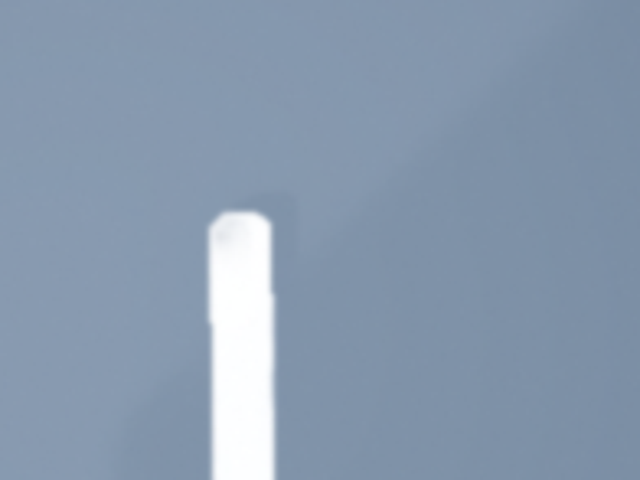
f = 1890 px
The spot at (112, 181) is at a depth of 4 inches.
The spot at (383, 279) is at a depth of 4 inches.
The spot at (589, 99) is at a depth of 4 inches.
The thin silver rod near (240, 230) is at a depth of 4 inches.
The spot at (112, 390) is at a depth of 4 inches.
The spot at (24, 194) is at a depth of 4 inches.
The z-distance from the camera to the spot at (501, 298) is 4 inches.
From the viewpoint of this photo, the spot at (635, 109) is 4 inches away.
